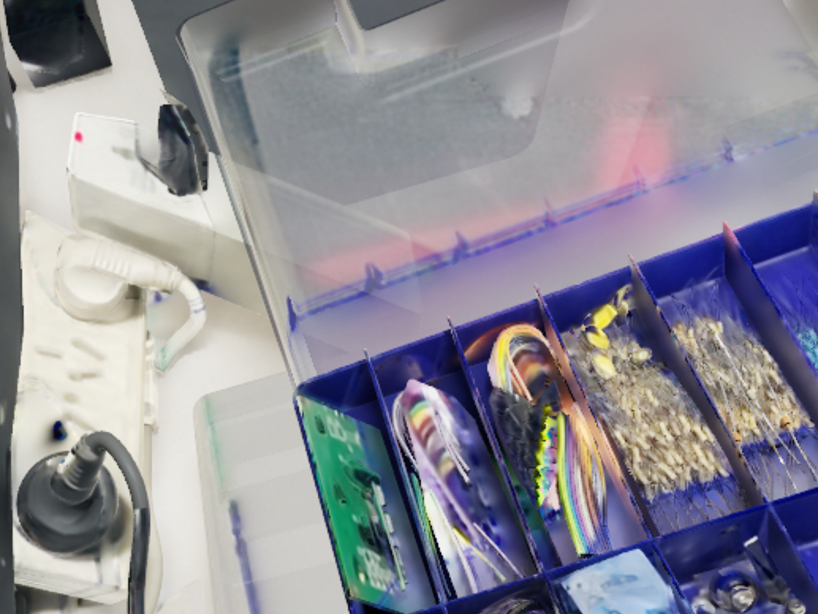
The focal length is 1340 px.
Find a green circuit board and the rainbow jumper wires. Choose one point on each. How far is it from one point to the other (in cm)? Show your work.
Green circuit board: pixel (388, 535), depth ≈ 42.3 cm
Rainbow jumper wires: pixel (571, 516), depth ≈ 40.3 cm
Offset in the image plane ≈ 5.4 cm
Depth offset = 42.3 - 40.3 = 2.0 cm
Distance = sqrt(offset in the image plane^2 + depth offset^2) = sqrt(5.4^2 + 2.0^2) = 5.8 cm
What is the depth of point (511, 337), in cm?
46.1
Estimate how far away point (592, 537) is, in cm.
40.0
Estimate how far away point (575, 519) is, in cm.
40.3
